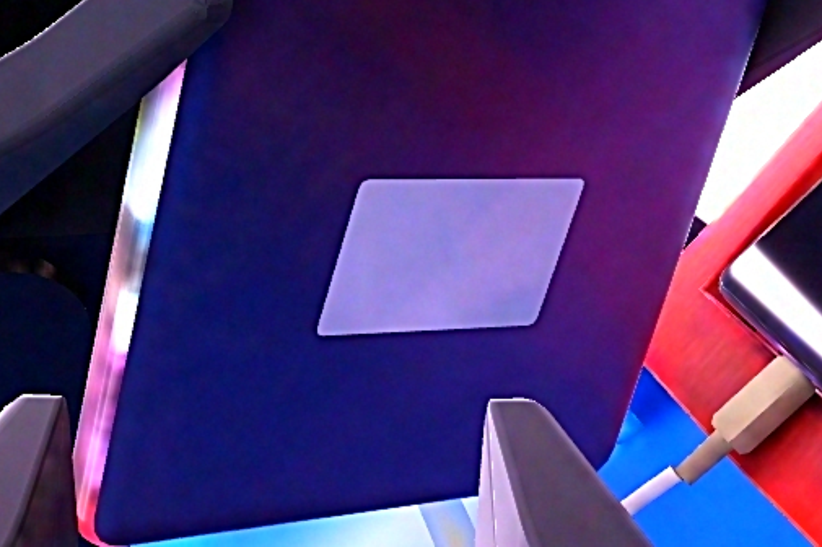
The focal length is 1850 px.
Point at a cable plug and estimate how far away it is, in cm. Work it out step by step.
Location: (744, 427)
Opposite edges: (682, 478), (800, 370)
Apparent size = sqrt((800 - 682)^2 + (478 - 370)^2) = 160 px
Physical size: about 3.0 cm
Depth = focal length * physical size / apparent size = 1850 * 3.0 / 160 = 34.7 cm
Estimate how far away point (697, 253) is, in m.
0.408
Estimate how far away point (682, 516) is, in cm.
165.5
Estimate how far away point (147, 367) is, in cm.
20.5
